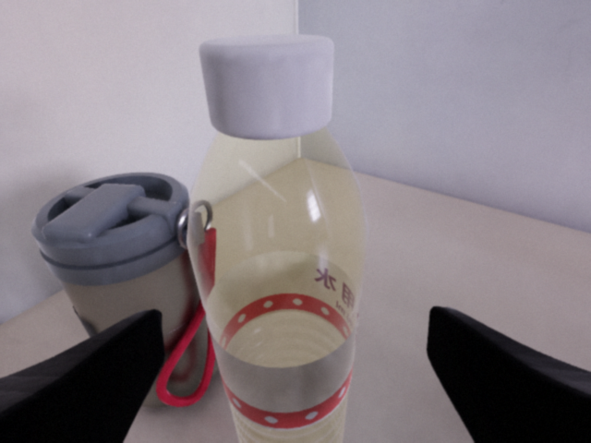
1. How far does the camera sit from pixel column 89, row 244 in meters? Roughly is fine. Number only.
0.15
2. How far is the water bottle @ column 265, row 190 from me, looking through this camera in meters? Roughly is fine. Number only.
0.07
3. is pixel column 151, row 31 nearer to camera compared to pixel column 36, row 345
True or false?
False.
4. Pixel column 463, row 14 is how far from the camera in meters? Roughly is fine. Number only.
0.36
